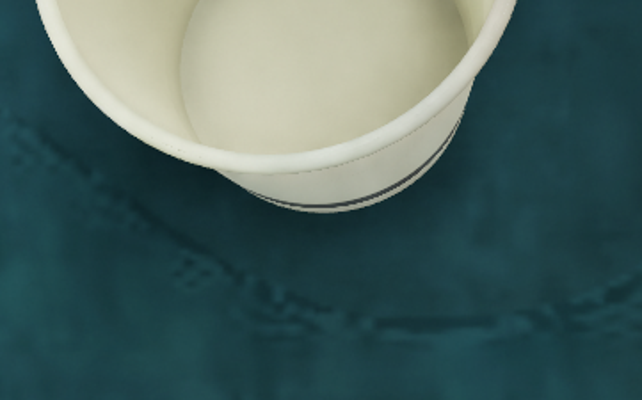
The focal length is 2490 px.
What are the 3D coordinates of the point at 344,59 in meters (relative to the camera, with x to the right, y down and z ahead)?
(0.004, -0.025, 0.447)

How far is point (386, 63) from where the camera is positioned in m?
0.45

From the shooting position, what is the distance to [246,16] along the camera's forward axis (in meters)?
0.45

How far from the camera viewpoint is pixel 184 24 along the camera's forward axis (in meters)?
0.45

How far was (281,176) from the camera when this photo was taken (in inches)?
15.30

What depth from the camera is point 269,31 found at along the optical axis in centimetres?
45.0

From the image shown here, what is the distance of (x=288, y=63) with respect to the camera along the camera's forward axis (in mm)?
448

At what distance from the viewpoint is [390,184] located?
42.9cm

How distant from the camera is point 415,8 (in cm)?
44.8

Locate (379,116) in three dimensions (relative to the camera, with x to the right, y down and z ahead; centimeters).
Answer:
(1.0, -1.5, 44.5)

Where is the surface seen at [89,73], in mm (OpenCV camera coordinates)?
(-34, -19, 368)

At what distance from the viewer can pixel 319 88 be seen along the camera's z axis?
1.466 feet
